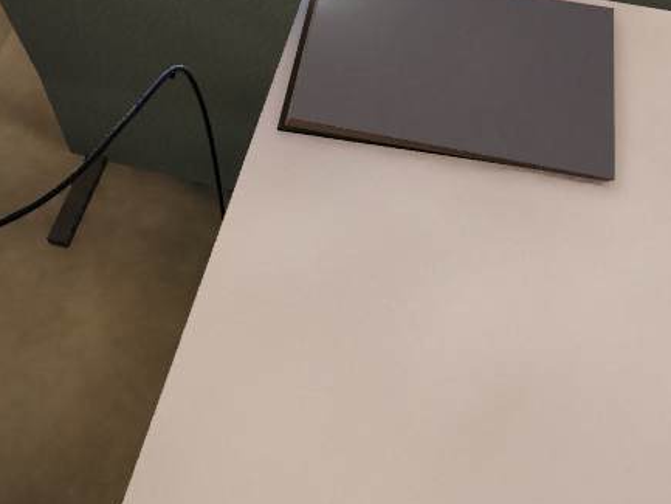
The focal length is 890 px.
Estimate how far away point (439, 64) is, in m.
0.877
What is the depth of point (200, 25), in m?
1.239
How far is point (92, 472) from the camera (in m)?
1.370
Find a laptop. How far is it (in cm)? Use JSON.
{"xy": [561, 64], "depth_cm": 86.9}
